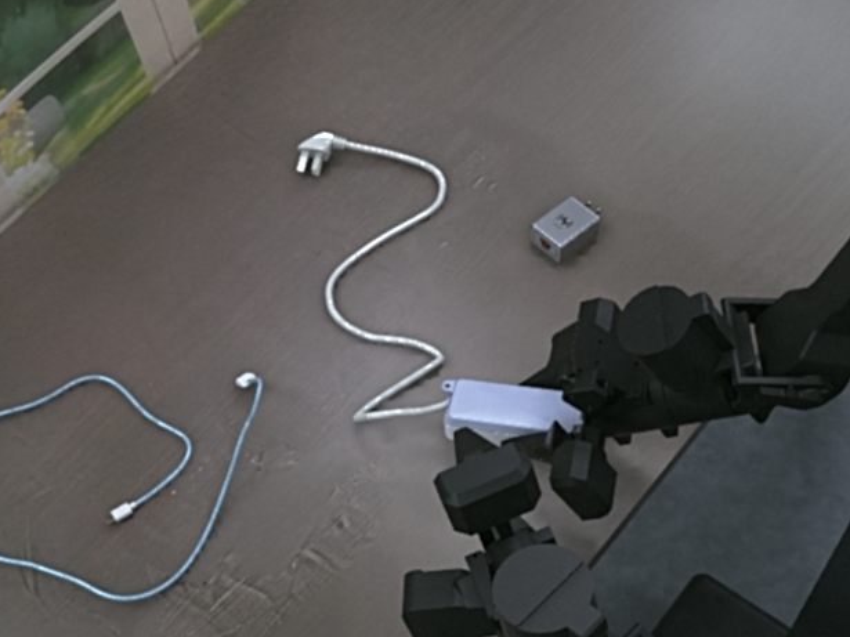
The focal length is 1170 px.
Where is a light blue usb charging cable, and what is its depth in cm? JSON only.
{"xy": [126, 509], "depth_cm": 102.0}
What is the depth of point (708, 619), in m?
1.55
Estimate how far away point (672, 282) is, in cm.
110.1
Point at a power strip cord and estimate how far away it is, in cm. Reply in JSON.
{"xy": [419, 373], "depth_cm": 106.1}
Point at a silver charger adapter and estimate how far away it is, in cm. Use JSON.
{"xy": [564, 227], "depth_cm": 111.3}
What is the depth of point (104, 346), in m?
1.12
